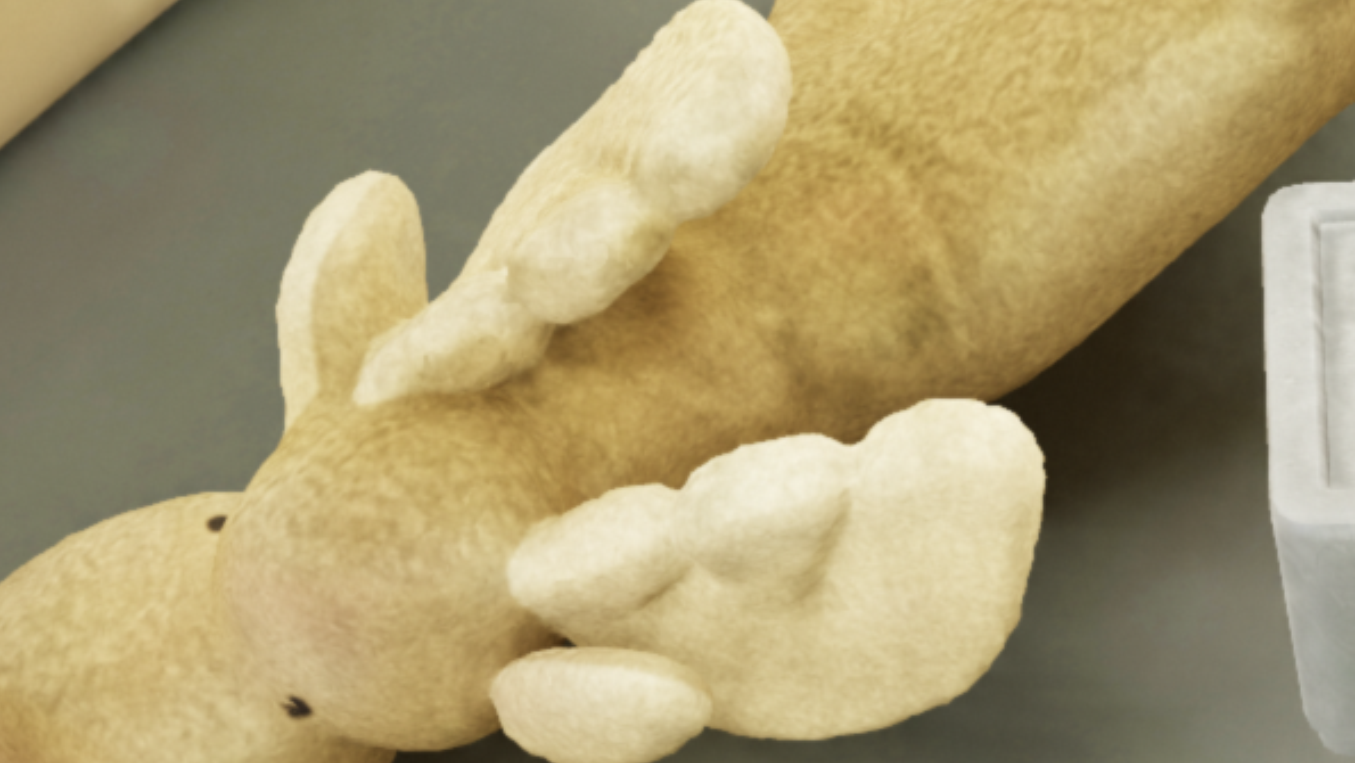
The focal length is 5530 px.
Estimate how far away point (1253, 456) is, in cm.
67.5
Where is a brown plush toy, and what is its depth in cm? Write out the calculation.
Pixel: (975, 203)
Opposite edges: (665, 27), (1022, 596)
Apparent span = √((1022 − 665)² + (596 − 27)²) = 672 px
True span ≈ 7.7 cm
Depth = focal length × true span / apparent span = 5530 × 7.7 / 672 = 63.4 cm
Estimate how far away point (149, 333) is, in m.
0.712
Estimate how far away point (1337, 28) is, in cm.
62.5
